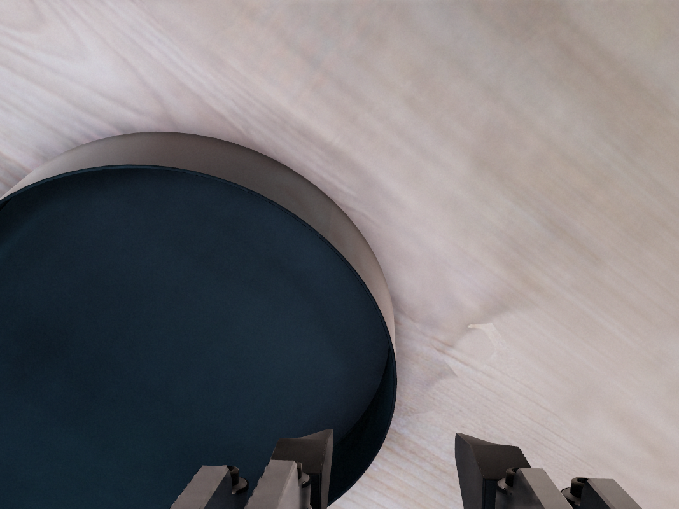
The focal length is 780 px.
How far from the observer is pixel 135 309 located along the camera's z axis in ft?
0.92

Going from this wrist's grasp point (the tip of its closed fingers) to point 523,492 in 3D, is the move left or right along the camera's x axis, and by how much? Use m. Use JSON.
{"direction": "right", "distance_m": 0.019}

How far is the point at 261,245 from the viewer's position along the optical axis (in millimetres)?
266

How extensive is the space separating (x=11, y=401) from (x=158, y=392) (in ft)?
0.19

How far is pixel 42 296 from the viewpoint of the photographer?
281 mm

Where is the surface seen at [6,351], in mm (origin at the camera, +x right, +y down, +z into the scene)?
(-125, 36, 294)

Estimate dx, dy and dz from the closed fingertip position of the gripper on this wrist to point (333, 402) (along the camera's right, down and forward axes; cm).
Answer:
(-1.9, 0.3, 6.7)

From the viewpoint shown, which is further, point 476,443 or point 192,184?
point 192,184

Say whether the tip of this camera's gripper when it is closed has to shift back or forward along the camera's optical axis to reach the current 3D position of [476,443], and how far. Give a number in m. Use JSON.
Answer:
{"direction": "back", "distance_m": 0.032}

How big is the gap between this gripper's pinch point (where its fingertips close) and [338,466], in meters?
0.07

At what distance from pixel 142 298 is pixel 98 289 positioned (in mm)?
16

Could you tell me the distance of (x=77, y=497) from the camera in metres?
0.33

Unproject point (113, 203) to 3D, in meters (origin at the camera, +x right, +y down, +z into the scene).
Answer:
(-0.076, -0.017, 0.262)

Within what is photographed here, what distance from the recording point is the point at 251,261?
0.27m

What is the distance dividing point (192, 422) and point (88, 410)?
0.04m

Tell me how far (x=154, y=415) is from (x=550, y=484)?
0.646 feet

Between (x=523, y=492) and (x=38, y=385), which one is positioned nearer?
(x=523, y=492)

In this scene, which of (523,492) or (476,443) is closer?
(523,492)

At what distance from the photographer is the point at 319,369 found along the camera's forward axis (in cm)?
28.9

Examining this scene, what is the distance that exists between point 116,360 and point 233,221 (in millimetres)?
76

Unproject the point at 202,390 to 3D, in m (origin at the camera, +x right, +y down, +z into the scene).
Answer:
(-0.052, 0.052, 0.297)

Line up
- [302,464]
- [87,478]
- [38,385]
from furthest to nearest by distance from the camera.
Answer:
[87,478] > [38,385] > [302,464]

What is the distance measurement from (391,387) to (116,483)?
0.13 metres

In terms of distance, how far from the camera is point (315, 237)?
26.3cm

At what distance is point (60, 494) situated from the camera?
1.075ft

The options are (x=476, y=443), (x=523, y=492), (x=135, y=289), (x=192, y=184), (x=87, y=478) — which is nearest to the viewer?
(x=523, y=492)

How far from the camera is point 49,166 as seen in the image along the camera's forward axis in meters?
0.24
